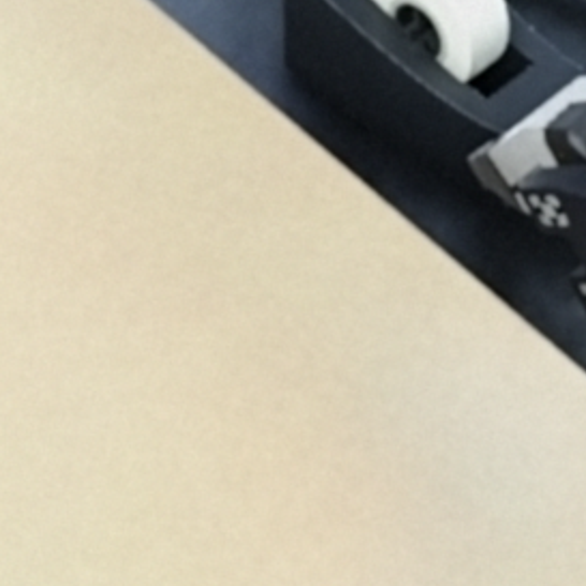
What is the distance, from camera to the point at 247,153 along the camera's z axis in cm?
26.9

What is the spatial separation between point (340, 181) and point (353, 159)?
17.3cm

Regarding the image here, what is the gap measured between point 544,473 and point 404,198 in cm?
21.3

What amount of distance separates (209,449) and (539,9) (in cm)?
31.3

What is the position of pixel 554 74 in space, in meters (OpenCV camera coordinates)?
(0.091, -0.077, 0.403)

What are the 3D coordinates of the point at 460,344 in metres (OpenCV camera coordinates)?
(0.035, 0.011, 0.238)

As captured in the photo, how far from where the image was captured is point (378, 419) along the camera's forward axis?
22.8 centimetres

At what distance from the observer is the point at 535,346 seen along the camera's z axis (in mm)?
237

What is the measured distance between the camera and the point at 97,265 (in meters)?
0.252

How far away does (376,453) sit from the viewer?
224 mm

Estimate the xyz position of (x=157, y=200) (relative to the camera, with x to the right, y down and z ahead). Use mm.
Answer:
(-32, -22, 262)

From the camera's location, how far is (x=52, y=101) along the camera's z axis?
0.281 meters

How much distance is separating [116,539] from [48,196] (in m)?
0.090

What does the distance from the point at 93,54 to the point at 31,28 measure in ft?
0.072

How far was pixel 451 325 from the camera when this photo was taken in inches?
9.46

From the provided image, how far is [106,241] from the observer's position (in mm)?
256

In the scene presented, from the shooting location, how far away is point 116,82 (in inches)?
11.18
